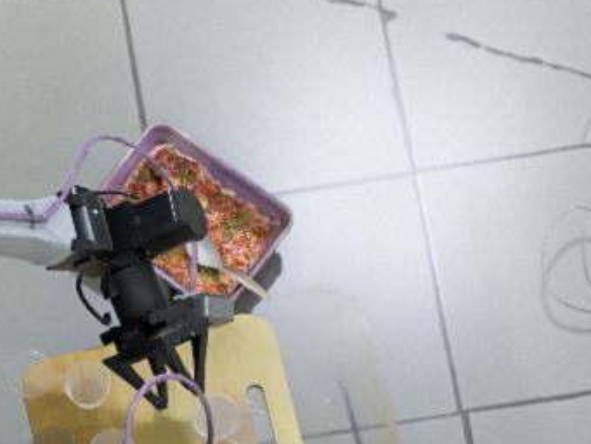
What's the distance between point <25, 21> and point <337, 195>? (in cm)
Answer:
43 cm
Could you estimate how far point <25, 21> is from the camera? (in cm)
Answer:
504 cm
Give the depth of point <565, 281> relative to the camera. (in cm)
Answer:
496 cm
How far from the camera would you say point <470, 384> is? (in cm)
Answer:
491 cm
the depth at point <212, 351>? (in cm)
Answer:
468 cm
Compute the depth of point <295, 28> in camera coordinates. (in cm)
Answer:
505 cm
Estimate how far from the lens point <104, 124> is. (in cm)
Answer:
500 cm
